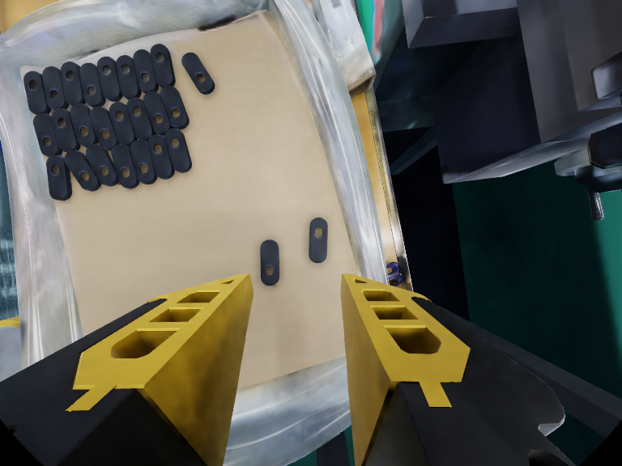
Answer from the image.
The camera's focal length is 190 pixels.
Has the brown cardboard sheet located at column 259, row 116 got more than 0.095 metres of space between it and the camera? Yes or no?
yes

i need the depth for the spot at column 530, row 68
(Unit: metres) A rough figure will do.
Looking through the camera, the spot at column 530, row 68 is about 0.14 metres away.

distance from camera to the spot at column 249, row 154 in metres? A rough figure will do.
The distance between the lens and the spot at column 249, row 154 is 0.21 metres.

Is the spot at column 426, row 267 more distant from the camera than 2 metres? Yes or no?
no

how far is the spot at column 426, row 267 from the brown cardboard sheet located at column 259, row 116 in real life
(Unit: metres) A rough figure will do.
The vector from the brown cardboard sheet located at column 259, row 116 to the spot at column 426, row 267 has a length of 1.06 metres.

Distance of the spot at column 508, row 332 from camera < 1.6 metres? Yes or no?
yes

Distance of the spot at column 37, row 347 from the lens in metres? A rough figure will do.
The distance between the lens and the spot at column 37, row 347 is 0.19 metres.

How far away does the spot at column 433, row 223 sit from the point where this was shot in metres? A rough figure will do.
The spot at column 433, row 223 lies at roughly 0.99 metres from the camera.

